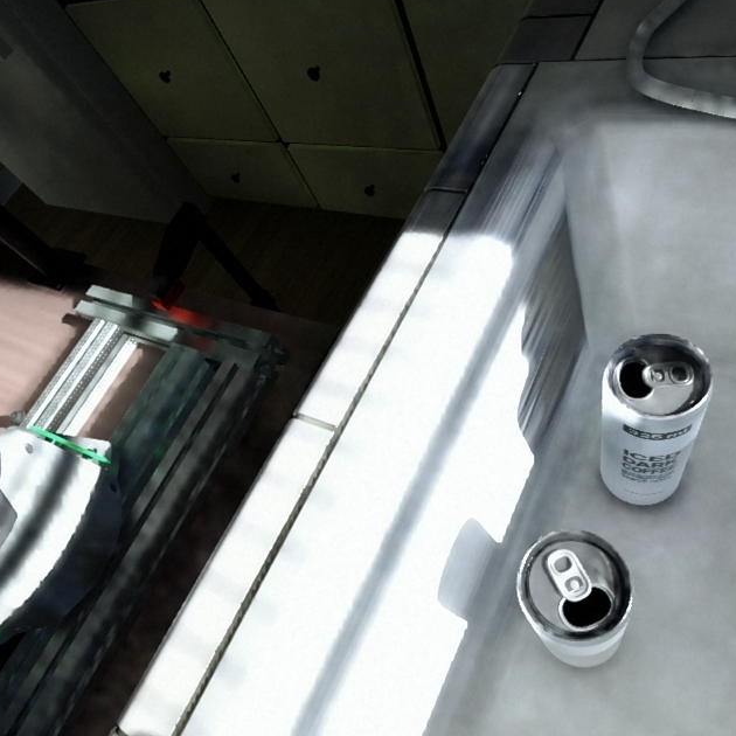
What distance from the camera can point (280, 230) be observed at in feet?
6.306

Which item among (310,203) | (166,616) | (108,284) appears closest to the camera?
(166,616)

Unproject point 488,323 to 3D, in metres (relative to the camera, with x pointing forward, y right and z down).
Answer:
(0.308, 0.063, -0.023)

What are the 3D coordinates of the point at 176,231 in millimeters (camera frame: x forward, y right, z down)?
(611, -191, -136)

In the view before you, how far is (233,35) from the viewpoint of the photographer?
4.325ft

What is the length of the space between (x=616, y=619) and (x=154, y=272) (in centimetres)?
52.3

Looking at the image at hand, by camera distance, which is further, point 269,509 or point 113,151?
point 113,151

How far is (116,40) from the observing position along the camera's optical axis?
4.999ft

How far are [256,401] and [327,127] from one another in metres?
1.048

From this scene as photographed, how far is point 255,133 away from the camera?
1576 millimetres

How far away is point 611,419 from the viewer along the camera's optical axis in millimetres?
342

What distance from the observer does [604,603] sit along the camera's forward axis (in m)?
0.287

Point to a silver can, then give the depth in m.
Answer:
(582, 619), 0.287 m

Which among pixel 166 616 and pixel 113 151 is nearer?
pixel 166 616

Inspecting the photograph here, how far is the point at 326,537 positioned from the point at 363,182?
4.557ft

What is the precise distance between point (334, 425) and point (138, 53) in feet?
5.160

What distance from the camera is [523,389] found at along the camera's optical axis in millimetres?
379

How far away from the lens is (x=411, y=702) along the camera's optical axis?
33.5cm
